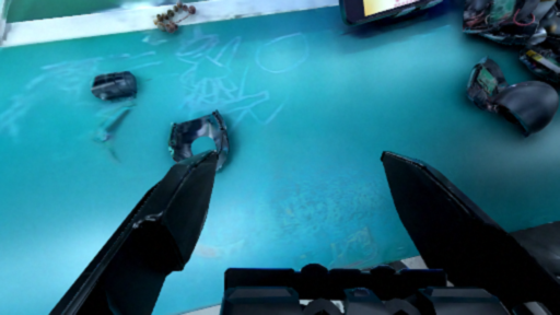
hey which is further back, the brown bead string near (166,26) or the surface at (102,195)
Options: the brown bead string near (166,26) | the surface at (102,195)
-> the brown bead string near (166,26)
Is the surface at (442,194) farther from the camera than the black motor barrel near (119,88)?
Options: No | Yes
-> No
What's the depth of the surface at (202,103) in this frame?
Options: 22 centimeters | 43 centimeters
-> 22 centimeters
Tell me the distance from the camera to the surface at (340,114).
Options: 12 centimeters | 4 centimeters | 7 centimeters | 22 centimeters
-> 22 centimeters
